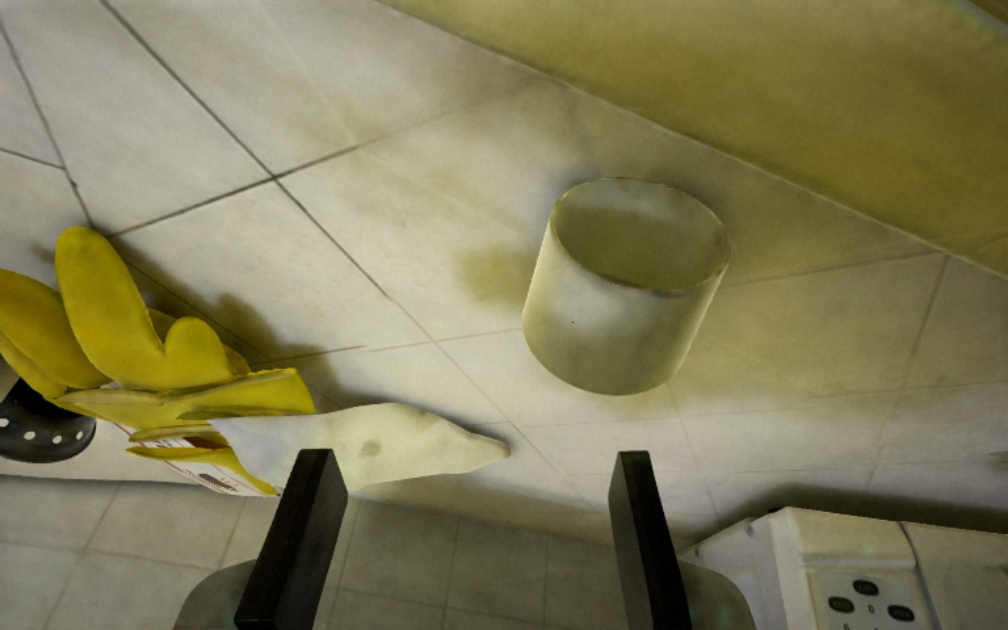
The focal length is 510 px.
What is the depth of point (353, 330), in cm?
26.8
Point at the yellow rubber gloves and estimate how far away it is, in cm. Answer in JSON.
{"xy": [172, 379], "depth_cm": 24.7}
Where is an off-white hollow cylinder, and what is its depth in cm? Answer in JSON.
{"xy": [614, 272], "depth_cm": 20.6}
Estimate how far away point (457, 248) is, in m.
0.21
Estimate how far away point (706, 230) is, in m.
0.17
